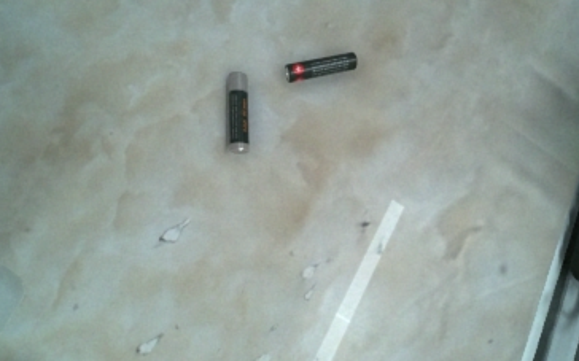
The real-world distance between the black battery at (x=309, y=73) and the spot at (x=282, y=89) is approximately 0.018 m.
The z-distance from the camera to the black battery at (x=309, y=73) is 0.165 m.
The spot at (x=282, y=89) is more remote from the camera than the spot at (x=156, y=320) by 0.027 m.
